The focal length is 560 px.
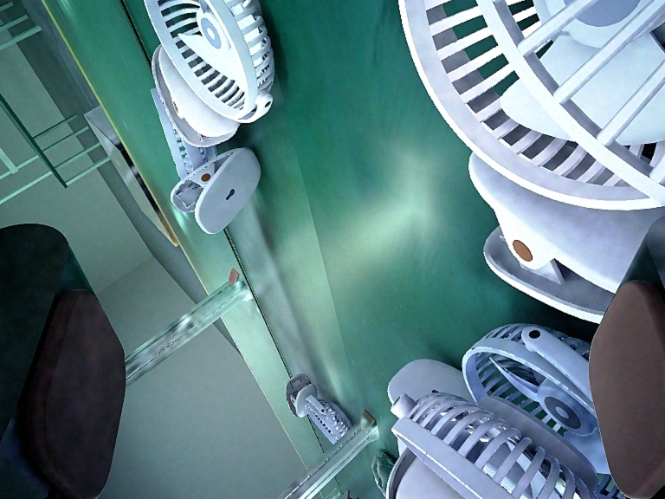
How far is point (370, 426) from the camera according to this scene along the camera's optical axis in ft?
3.320

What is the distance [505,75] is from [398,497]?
0.306 meters

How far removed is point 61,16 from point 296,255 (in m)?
0.678

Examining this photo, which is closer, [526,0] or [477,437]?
[526,0]

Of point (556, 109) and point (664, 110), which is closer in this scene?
point (556, 109)

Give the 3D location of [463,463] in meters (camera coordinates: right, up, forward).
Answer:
(0.064, -0.104, 0.271)

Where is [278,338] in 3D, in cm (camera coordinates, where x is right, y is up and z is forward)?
(-13.3, -21.8, 136.7)

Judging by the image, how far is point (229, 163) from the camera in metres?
0.633

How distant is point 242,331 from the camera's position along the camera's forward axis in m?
1.821

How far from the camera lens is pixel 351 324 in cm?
76.3

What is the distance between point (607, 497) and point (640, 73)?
11.88 inches

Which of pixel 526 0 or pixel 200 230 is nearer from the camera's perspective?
pixel 526 0

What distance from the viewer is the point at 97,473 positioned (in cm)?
9.5

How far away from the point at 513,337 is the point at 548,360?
0.114 ft

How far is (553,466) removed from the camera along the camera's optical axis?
0.880 ft

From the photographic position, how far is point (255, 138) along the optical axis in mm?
646

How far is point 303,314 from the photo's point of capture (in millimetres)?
998

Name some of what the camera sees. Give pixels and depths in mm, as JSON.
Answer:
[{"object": "white fan", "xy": [223, 192], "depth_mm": 646}]
